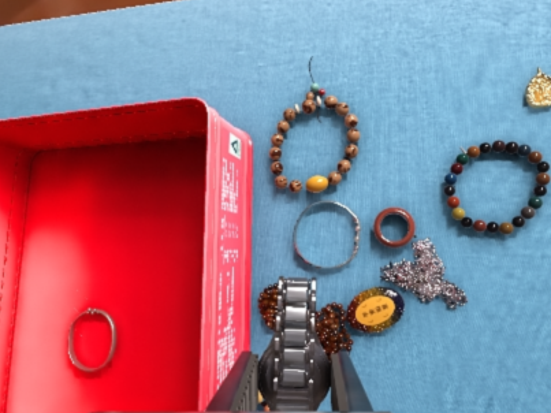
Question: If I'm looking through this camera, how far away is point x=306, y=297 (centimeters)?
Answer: Close to 15.0 cm.

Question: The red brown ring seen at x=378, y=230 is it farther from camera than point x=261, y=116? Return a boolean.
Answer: false

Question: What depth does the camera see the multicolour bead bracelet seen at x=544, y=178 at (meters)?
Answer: Its depth is about 0.220 m.

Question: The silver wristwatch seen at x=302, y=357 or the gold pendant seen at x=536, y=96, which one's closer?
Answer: The silver wristwatch, it seems.

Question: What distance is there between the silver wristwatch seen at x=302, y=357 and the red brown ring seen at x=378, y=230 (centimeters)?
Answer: That's roughly 12.8 cm.

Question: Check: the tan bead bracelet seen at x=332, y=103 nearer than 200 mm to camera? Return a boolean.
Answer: false

